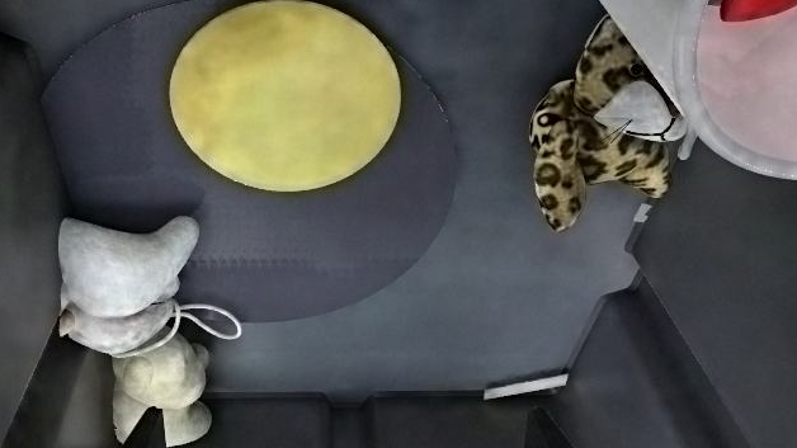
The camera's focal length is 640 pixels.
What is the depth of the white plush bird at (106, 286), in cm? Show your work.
Actual size ≈ 4.1 cm
Edge pixels: (60, 287), (178, 286)
Size in pixels = √((178 - 60)² + (287 - 286)²) = 118 px
Distance = focal length · actual size / size in pixels = 640 · 4.1 / 118 = 22.2 cm
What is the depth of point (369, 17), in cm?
18.9
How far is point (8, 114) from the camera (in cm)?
18.2
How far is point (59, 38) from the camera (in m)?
0.191
